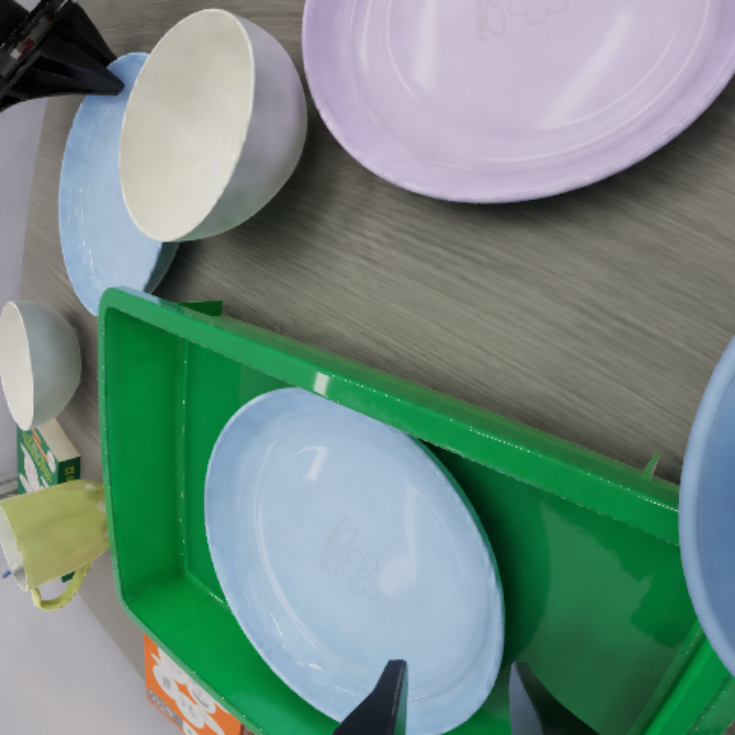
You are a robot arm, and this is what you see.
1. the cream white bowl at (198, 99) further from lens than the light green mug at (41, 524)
No
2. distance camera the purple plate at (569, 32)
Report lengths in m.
0.184 m.
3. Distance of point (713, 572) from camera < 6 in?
Yes
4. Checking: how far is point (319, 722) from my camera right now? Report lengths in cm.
I'd say 29.0 cm.
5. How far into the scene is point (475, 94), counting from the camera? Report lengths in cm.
Somewhere near 21.3 cm.
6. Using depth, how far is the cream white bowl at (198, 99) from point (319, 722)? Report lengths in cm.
About 38.2 cm.
